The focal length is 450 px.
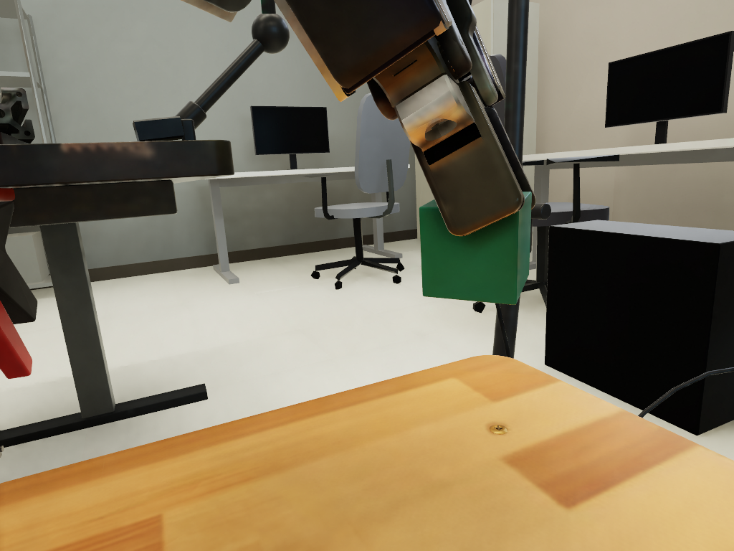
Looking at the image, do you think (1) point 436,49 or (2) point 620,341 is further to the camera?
(2) point 620,341

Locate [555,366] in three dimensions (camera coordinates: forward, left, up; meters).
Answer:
(1.520, -0.629, -0.303)

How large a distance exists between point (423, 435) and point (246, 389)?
4.692 feet

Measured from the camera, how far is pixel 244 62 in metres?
0.516

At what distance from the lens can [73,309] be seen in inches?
49.89

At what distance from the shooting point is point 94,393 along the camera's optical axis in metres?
1.324

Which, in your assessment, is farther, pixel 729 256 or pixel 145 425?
pixel 145 425

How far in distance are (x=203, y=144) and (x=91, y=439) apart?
1249mm

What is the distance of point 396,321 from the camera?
6.919 ft

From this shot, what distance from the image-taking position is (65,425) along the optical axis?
4.259 feet

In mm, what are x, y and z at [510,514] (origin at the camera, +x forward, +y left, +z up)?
(135, -42, -71)

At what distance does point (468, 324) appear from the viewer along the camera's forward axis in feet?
6.611

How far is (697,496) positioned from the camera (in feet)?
0.452

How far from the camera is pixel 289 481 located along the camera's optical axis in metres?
0.155

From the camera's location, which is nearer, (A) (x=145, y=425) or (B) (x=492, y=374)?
(B) (x=492, y=374)

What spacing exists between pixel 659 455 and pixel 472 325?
1888 mm
